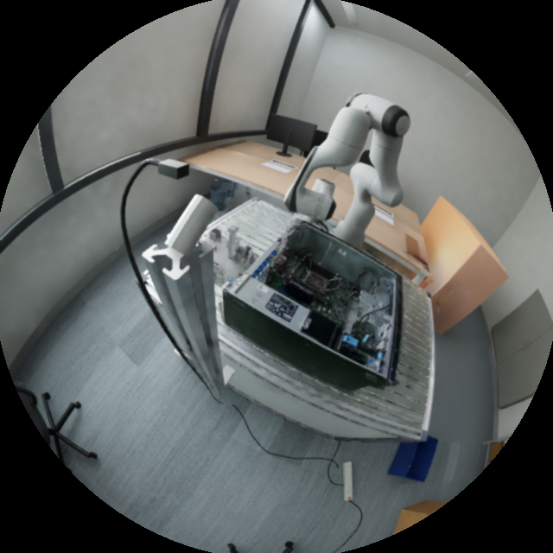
Tell me whether the spot at (143, 165) is closer to the camera than the open computer case located at (299, 332).
Answer: yes
Guess how far the power strip located at (346, 473) is from the lens.
Answer: 0.78 m
I need to know if the spot at (128, 204) is closer than 3 m to the camera.
Answer: yes
Checking: how far is the spot at (338, 186) from the power strip located at (346, 473)?
Answer: 2.39 m
Compute the norm of the vector from the spot at (112, 278) to the open computer case located at (299, 332).
Answer: 1.79 m
camera to the spot at (263, 158) distance pls
Answer: 1.82 m
